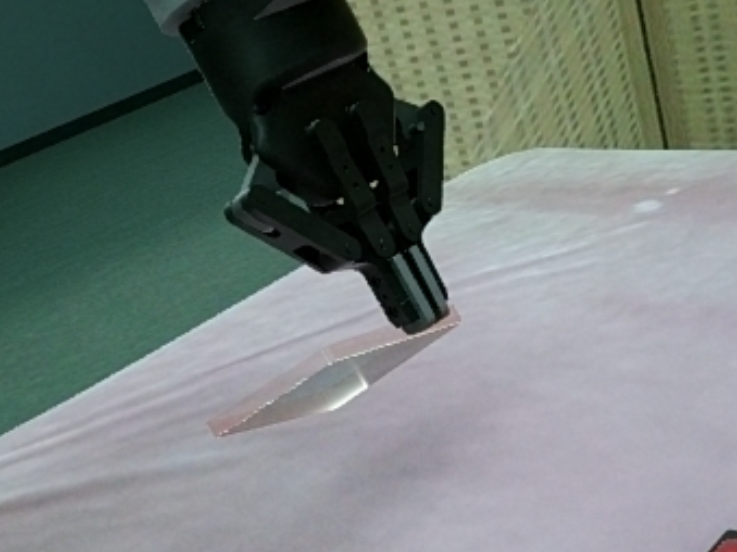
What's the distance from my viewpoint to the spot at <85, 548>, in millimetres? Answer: about 657 mm
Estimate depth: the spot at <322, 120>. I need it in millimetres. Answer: about 508 mm
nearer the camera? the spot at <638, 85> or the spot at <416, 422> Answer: the spot at <416, 422>
